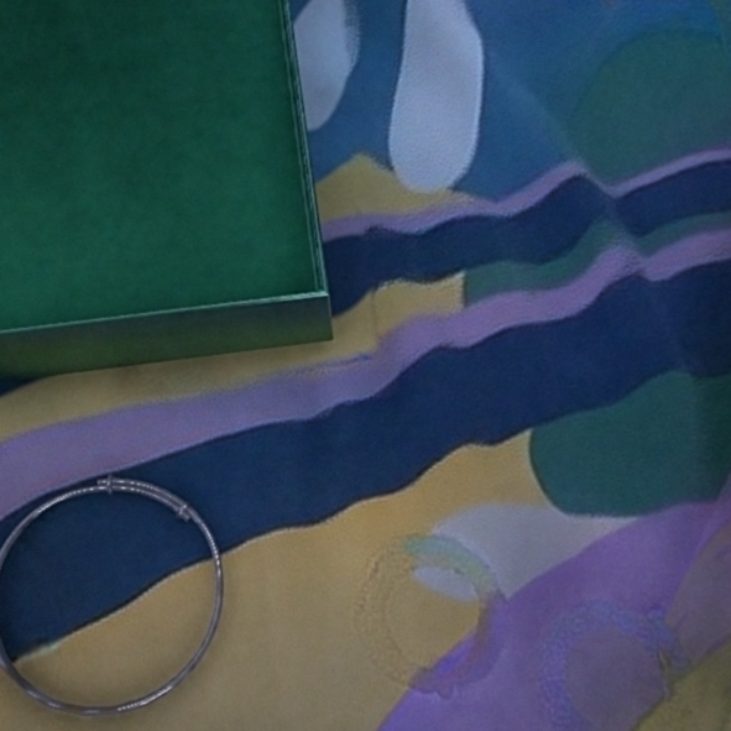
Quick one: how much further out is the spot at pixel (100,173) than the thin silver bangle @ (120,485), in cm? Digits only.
4.2
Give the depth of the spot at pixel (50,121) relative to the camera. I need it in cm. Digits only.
29.0
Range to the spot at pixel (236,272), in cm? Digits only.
26.8
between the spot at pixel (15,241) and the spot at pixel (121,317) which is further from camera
spot at pixel (15,241)
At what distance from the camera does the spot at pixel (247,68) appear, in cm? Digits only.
29.9
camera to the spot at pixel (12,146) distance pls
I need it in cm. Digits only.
28.6
